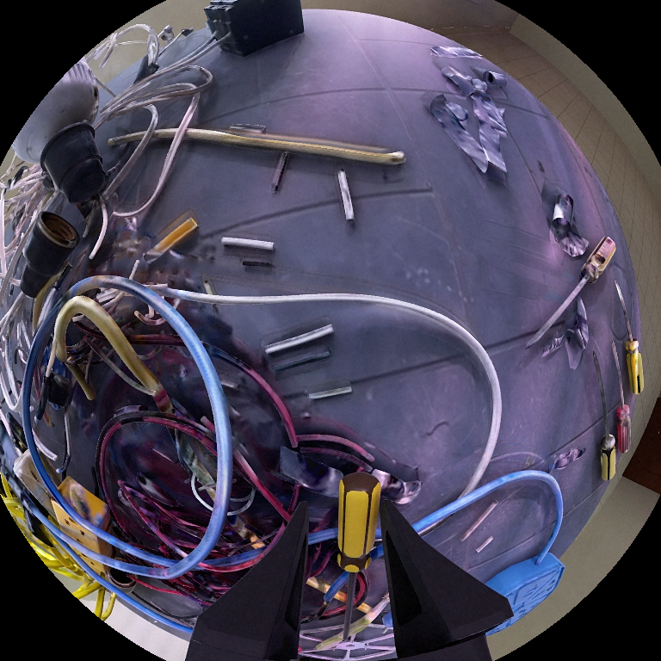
Input: How big is the depth gap between the spot at pixel x=294, y=57 and the yellow screwdriver near x=357, y=501?
[A] 90 millimetres
[B] 19 millimetres
[C] 41 millimetres
Output: [C] 41 millimetres
Input: If you measured straight from the spot at pixel x=299, y=135 to the blue cord near x=221, y=405 with a ruler, what would you get?
[A] 264 millimetres
[B] 424 millimetres
[C] 102 millimetres
[D] 164 millimetres
Output: [D] 164 millimetres
Input: Which would the camera see as farther away: the black lamp holder near x=58, y=248 or the spot at pixel x=394, y=95?
[A] the black lamp holder near x=58, y=248
[B] the spot at pixel x=394, y=95
Output: [B] the spot at pixel x=394, y=95
Input: Given the blue cord near x=221, y=405 and the spot at pixel x=122, y=328, return the one farther from the camera.
[A] the spot at pixel x=122, y=328
[B] the blue cord near x=221, y=405
Output: [A] the spot at pixel x=122, y=328
